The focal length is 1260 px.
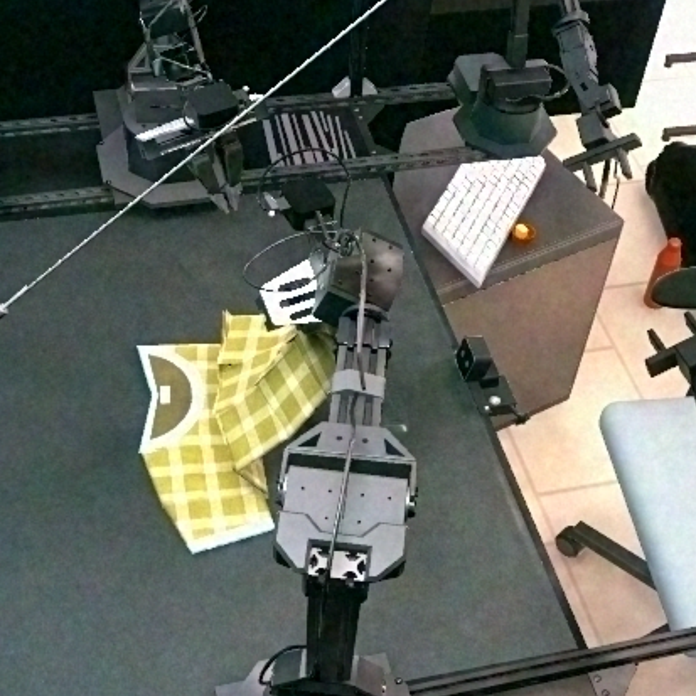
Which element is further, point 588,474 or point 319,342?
point 588,474

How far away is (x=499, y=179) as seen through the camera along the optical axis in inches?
90.70

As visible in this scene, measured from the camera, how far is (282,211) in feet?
4.09

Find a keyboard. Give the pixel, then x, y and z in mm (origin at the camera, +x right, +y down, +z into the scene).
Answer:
[476,198], at (229, -269, 2259)

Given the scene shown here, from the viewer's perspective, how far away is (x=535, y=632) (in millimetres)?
1395

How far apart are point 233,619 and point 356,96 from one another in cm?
95.6

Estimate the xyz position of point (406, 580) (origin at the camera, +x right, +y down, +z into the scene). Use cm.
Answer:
(6.7, 26.4, 142.8)

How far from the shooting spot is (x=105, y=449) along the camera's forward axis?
1.52 metres

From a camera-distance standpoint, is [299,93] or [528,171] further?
[528,171]

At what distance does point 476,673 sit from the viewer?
1334mm

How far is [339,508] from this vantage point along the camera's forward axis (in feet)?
2.95

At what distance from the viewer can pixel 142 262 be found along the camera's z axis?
175.0 cm

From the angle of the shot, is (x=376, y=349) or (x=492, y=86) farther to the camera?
(x=492, y=86)

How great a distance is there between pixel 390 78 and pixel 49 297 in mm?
691

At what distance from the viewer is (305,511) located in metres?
0.92

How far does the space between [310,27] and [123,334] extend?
2.001ft

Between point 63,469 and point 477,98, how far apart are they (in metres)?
0.88

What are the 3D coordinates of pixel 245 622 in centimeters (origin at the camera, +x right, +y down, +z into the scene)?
(-11.3, 30.1, 137.6)
